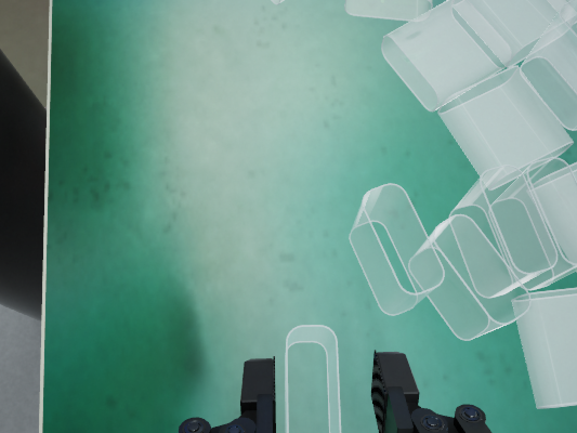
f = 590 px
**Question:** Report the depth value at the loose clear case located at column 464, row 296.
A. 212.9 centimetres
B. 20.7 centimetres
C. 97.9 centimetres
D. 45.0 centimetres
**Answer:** B

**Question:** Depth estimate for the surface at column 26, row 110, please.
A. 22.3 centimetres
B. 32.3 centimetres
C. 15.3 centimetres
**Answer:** B

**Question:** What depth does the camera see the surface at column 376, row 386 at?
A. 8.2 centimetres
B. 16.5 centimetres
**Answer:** B

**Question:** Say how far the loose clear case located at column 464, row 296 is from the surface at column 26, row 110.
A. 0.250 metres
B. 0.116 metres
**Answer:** A

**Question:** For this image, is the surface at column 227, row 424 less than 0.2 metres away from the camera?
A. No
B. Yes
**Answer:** B

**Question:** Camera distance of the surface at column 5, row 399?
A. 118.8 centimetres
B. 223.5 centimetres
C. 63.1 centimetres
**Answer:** C

